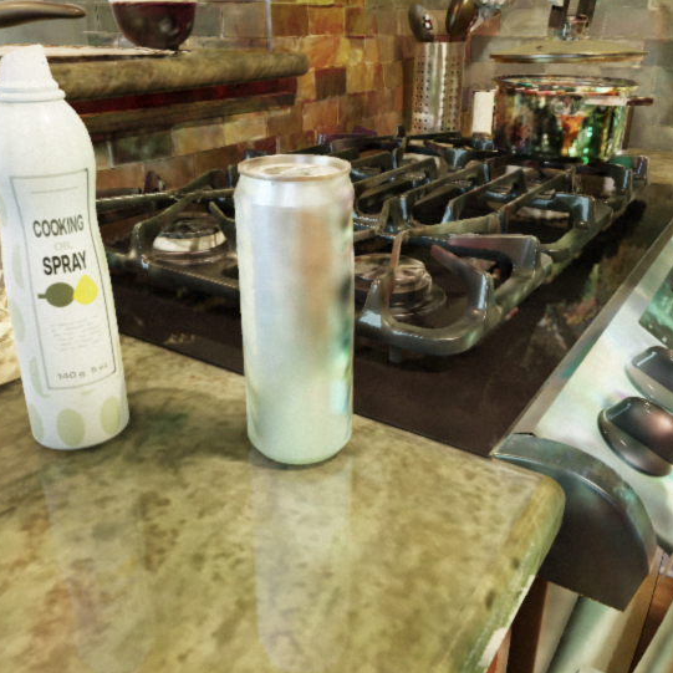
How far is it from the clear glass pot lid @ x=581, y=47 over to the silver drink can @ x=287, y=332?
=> 0.648 meters.
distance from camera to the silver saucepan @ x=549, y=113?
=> 0.807 meters.
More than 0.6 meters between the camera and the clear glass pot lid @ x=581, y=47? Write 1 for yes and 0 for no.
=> 1
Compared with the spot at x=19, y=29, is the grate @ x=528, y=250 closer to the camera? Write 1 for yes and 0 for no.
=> 1
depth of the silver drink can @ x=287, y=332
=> 0.332 meters.
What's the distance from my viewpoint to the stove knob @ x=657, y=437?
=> 0.408 meters.
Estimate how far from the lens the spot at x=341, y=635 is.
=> 0.271 meters.
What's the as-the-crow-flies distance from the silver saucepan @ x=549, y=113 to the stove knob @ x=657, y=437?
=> 0.516 meters.
